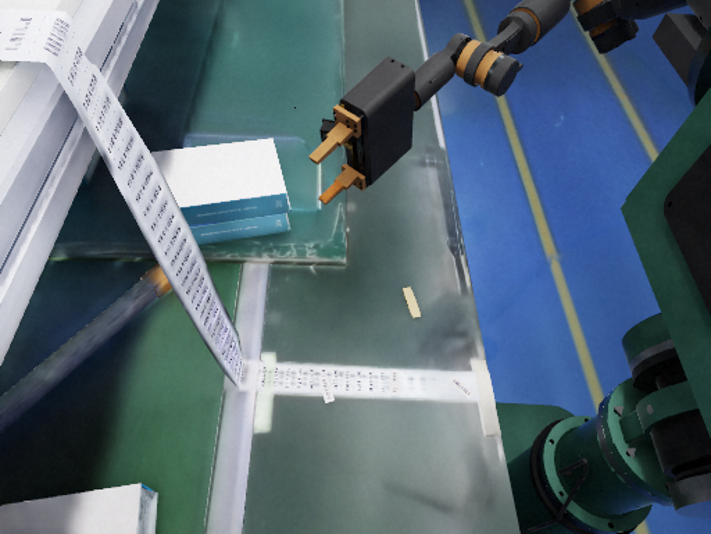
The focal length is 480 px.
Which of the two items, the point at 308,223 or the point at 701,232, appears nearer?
the point at 701,232

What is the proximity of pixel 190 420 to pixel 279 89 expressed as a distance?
622 millimetres

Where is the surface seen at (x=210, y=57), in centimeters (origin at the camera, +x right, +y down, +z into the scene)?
(-28.6, -41.2, 95.0)

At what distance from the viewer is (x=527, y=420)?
1088 mm

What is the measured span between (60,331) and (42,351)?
3.0 centimetres

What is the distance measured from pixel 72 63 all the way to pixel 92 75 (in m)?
0.020

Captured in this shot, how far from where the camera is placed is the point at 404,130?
25.37 inches

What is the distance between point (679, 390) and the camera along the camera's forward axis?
15.65 inches

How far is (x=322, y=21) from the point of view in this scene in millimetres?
1062

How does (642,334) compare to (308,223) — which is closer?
(642,334)

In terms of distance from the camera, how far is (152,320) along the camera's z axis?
626mm

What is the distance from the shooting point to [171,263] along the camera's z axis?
0.351 metres

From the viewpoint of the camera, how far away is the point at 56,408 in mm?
553

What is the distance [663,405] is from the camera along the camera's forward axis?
1.331 feet

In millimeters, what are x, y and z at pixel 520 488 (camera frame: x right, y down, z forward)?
(228, 306, 666)

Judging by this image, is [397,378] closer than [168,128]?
Yes

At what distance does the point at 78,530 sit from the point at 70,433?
0.125m
